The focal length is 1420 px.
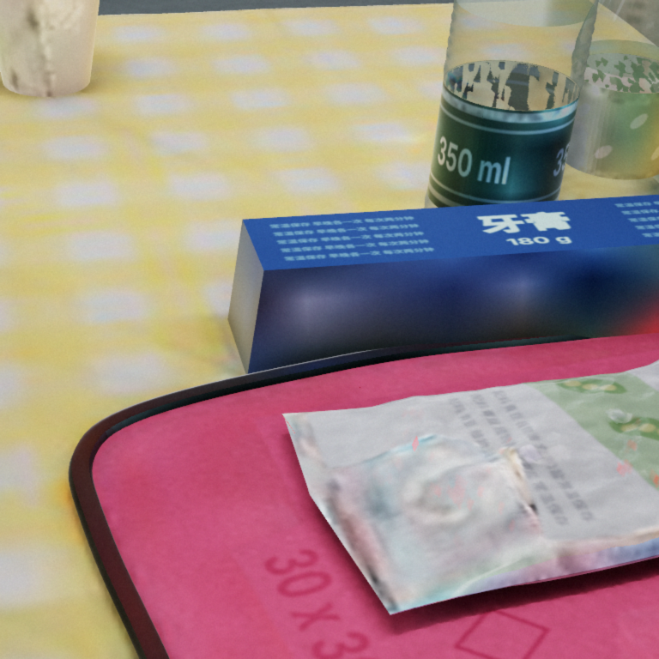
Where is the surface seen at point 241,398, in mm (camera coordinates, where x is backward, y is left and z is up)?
(-542, 34, -26)

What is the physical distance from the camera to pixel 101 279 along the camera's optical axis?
24.63 inches

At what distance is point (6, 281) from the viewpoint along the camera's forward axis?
0.620 meters

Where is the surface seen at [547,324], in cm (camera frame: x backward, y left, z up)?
(-58.6, -9.0, 0.2)

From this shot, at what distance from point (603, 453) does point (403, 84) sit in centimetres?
40.7

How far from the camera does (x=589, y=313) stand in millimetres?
588

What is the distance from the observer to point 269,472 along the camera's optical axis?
1.649 ft

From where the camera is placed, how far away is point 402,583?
441 mm

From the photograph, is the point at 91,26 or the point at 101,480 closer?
the point at 101,480

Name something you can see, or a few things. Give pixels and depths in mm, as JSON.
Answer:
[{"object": "dark blue long box", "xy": [334, 259], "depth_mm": 560}]

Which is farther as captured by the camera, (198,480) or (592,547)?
(198,480)

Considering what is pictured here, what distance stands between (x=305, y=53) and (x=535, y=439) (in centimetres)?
45.6

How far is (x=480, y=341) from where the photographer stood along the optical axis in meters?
0.581

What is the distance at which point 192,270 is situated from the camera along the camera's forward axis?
636 mm

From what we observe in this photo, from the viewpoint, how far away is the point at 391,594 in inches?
17.21

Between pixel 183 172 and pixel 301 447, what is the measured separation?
26.2 cm

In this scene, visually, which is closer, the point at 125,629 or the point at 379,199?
the point at 125,629

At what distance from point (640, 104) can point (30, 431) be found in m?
0.304
